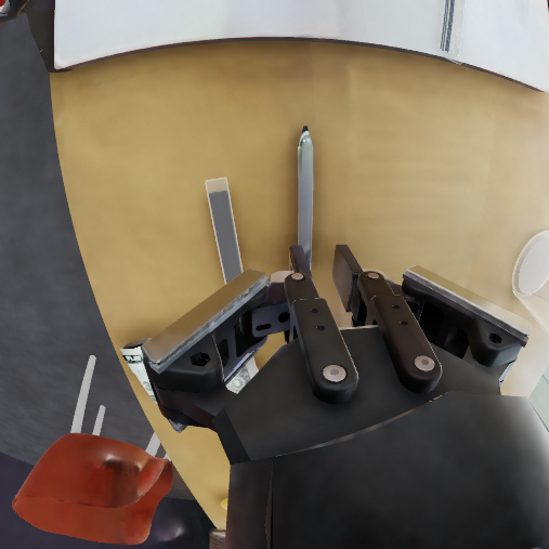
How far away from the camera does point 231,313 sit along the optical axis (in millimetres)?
102

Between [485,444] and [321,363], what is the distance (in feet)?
0.16

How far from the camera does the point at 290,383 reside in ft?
0.26

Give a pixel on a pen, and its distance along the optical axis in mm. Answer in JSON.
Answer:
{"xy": [302, 219], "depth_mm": 161}

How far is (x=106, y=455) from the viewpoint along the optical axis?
2.518ft

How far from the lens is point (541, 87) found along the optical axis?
0.12 m

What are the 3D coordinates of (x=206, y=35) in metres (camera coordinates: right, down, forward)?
(-0.030, -0.109, 0.107)

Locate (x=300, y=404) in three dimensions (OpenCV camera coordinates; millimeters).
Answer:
(7, 32, 72)

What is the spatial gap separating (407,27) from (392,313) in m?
0.14

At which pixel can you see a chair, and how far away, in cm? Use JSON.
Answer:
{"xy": [105, 497], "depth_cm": 63.1}

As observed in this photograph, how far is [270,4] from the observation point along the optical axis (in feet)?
0.33

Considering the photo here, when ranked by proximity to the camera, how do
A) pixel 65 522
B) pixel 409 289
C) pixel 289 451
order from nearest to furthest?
1. pixel 289 451
2. pixel 409 289
3. pixel 65 522

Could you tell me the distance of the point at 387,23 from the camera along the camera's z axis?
0.10 m

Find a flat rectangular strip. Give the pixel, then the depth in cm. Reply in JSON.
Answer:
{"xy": [451, 48], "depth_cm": 10.7}

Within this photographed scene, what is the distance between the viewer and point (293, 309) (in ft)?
0.33

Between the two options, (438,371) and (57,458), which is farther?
(57,458)

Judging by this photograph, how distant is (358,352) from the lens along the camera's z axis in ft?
0.29

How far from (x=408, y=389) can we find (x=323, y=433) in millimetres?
26

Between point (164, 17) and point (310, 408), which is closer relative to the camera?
point (310, 408)
